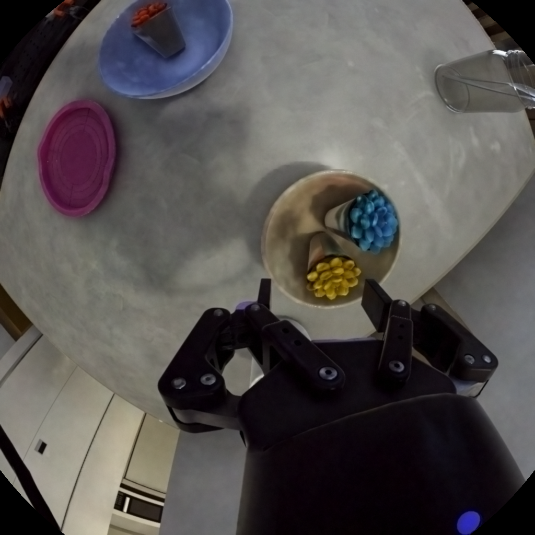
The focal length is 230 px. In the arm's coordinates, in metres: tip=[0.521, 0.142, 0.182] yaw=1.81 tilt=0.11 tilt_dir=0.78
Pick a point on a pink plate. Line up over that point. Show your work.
Pink plate: pixel (81, 155)
Spot straight below the gripper: (296, 232)
Error right in the picture ≈ -0.308 m
Error up in the picture ≈ 0.137 m
Picture right, in the arm's axes = (cos(yaw), sin(yaw)) = (cos(1.81), sin(1.81)) = (-0.237, 0.972)
Picture up, in the arm's axes = (-sin(yaw), cos(yaw)) = (-0.972, -0.237)
Move = error right × picture right + error up × picture up = -0.308 × (-0.237, 0.972) + 0.137 × (-0.972, -0.237) = (-0.060, -0.332) m
Goal = tip + move = (0.521, 0.142) + (-0.060, -0.332) = (0.461, -0.190) m
Distance to move = √((-0.060)² + (-0.332)²) = 0.337 m
Lined up to begin with (within 0.02 m)? 0.337 ≥ 0.02, so no
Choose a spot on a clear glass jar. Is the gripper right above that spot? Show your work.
Clear glass jar: pixel (449, 80)
Spot straight below the gripper: (296, 232)
Error right in the picture ≈ 0.199 m
Error up in the picture ≈ 0.228 m
Picture right, in the arm's axes = (cos(yaw), sin(yaw)) = (cos(1.81), sin(1.81)) = (-0.237, 0.972)
Picture up, in the arm's axes = (-sin(yaw), cos(yaw)) = (-0.972, -0.237)
Move = error right × picture right + error up × picture up = 0.199 × (-0.237, 0.972) + 0.228 × (-0.972, -0.237) = (-0.269, 0.139) m
Goal = tip + move = (0.521, 0.142) + (-0.269, 0.139) = (0.252, 0.281) m
Distance to move = √((-0.269)² + 0.139²) = 0.303 m
Lined up (within 0.02 m)? 0.303 ≥ 0.02, so no
